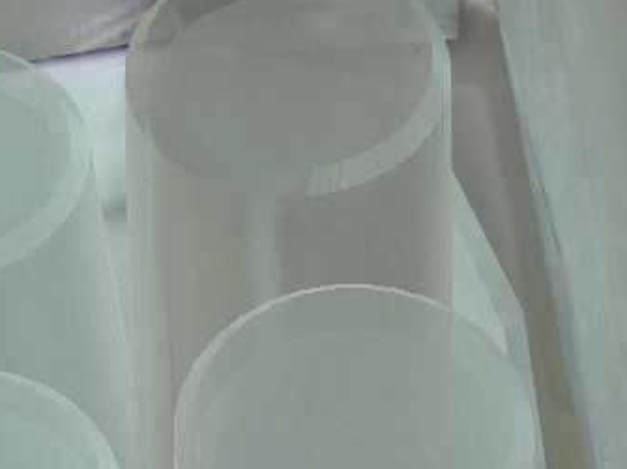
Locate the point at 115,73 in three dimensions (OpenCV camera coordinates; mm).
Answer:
(-43, -35, 616)

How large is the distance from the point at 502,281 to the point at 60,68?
109 mm

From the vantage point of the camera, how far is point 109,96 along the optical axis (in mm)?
618

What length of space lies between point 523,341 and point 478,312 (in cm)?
1.5

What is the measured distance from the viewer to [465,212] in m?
0.591

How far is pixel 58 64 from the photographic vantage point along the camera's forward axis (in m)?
0.616

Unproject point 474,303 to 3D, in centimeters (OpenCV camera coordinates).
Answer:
(3.3, 1.4, 58.4)

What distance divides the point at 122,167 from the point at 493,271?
9.2cm

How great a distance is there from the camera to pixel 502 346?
0.573m

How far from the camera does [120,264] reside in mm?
618

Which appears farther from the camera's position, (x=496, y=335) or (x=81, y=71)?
(x=81, y=71)

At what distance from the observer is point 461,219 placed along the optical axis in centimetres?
59.0

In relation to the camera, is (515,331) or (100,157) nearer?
(515,331)

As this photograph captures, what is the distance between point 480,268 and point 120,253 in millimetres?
85

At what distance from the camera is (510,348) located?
1.872 ft

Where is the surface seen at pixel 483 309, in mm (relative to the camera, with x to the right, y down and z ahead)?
(35, 15, 580)

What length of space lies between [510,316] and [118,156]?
101 millimetres

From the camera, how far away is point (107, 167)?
62.4 cm

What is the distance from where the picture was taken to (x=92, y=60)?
617mm

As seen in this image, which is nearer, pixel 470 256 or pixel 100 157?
pixel 470 256

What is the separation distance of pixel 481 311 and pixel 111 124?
0.096 meters
